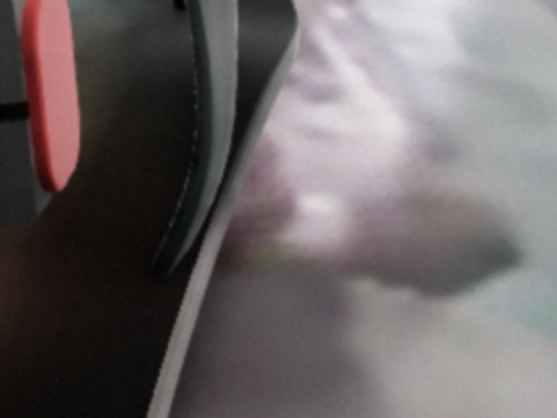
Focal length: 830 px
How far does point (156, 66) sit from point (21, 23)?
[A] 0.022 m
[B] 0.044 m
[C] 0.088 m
[C]
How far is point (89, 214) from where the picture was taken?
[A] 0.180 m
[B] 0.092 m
[A]
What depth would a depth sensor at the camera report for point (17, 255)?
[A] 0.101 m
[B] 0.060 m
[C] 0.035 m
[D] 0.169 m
[D]
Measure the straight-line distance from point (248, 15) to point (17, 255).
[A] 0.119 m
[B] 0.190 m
[A]
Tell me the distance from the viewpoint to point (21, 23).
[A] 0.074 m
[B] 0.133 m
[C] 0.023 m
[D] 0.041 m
[B]
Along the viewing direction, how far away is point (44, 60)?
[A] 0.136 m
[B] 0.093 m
[A]
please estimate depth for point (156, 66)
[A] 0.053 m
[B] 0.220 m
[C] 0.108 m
[B]
